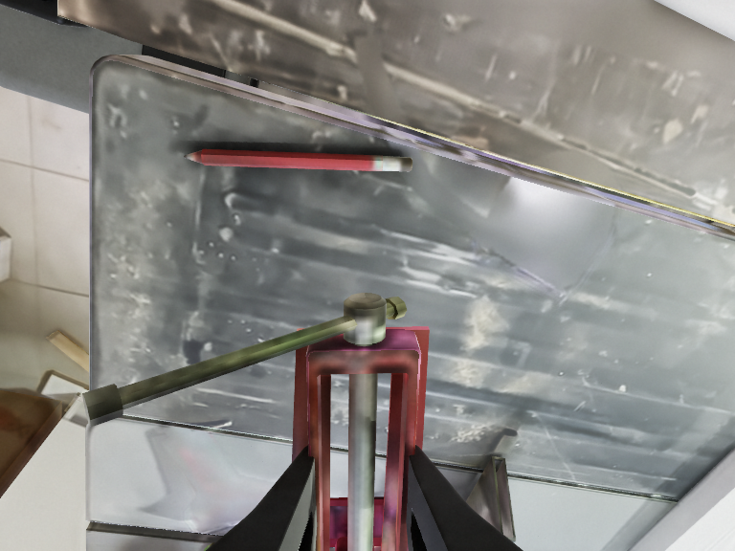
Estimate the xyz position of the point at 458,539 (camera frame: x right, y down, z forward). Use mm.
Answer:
(14, 40, 65)

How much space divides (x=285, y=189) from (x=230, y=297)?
0.08 m

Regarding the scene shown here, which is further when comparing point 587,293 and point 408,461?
point 587,293

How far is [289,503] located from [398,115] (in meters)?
0.19

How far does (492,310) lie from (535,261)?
0.04 metres

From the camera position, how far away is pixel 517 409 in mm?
327

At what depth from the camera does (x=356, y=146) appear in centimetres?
23.0

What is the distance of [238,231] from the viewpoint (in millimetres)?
248

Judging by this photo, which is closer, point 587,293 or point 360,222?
point 360,222

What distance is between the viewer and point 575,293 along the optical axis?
0.925 ft

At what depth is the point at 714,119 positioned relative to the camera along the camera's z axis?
0.764 ft

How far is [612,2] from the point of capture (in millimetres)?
204

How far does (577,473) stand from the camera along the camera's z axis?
36.6 centimetres

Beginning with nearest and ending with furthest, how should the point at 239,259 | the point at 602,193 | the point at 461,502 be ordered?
the point at 461,502 < the point at 239,259 < the point at 602,193

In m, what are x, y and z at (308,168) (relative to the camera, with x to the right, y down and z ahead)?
(-0.032, -0.057, 0.228)

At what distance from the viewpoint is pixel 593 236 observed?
0.26 meters

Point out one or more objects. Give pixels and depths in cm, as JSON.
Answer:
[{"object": "red corner clamp", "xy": [357, 334], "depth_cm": 8.9}, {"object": "red pencil", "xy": [373, 165], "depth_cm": 22.6}]

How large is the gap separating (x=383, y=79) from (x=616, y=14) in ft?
0.38
